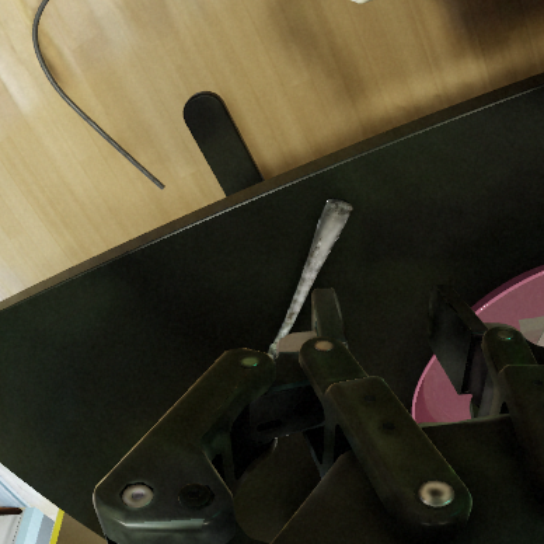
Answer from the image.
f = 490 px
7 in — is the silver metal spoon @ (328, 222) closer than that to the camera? no
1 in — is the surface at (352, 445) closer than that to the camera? no
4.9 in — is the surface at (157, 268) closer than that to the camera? no
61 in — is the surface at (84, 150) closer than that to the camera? yes
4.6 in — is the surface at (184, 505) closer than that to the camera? yes
